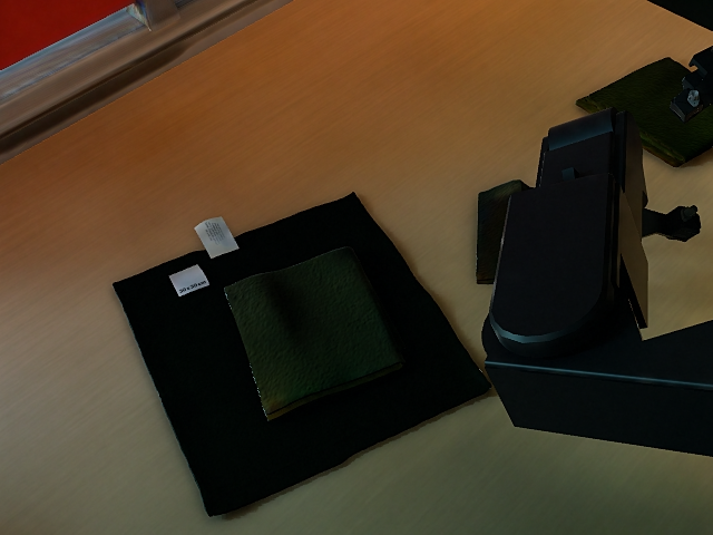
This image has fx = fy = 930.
### How far off is the black towel near (164, 320) from the folded dark green towel near (285, 324) in millimetres?
137 mm

### The spot at (98, 159) vs the black towel near (164, 320), which is nearer the lens?
The black towel near (164, 320)

### Which of the two, the spot at (570, 526) or the spot at (309, 60), is further from the camera?
The spot at (309, 60)

### Measure the straight-line distance from the spot at (138, 216) to the spot at (369, 249). [millimetres]
279 mm

### Depth reading at the folded dark green towel near (285, 324) in millimetres?
967 mm

### So how far is the spot at (570, 526) from the spot at (98, 159) in millimetres?
715 mm

